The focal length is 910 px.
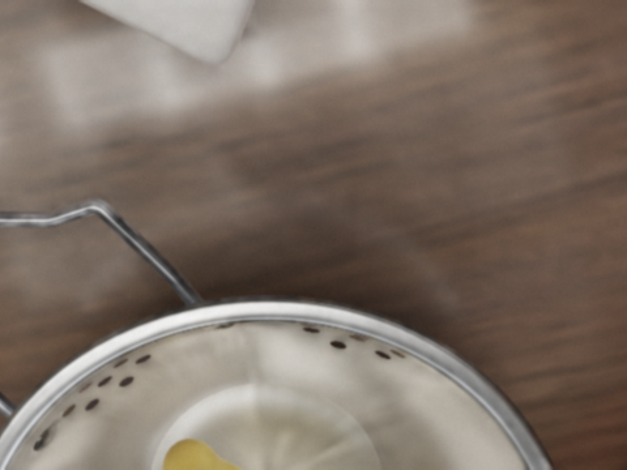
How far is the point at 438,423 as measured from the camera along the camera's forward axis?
16.5 cm

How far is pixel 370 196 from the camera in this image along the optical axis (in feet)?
0.552

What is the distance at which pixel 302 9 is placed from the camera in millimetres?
159

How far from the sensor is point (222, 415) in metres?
0.172

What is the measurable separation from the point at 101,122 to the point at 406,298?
6.6 cm

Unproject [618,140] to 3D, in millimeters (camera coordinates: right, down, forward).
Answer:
(55, -17, 168)

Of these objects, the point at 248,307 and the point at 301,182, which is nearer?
the point at 248,307

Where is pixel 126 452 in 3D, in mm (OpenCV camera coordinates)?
(-35, 41, 169)

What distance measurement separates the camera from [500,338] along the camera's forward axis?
0.177 metres

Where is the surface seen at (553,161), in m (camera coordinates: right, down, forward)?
(0.044, -0.013, 0.168)

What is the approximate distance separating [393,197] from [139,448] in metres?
0.067

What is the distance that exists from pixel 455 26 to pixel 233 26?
52mm

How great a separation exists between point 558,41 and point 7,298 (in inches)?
4.39

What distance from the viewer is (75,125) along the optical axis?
0.162m

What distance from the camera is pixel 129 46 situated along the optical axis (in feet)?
0.521

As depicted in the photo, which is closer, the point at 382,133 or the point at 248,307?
the point at 248,307

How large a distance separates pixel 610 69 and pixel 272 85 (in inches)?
2.37

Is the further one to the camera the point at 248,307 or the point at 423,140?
the point at 423,140

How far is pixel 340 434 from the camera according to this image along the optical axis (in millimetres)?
174

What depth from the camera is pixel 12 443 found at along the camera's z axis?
0.453 ft
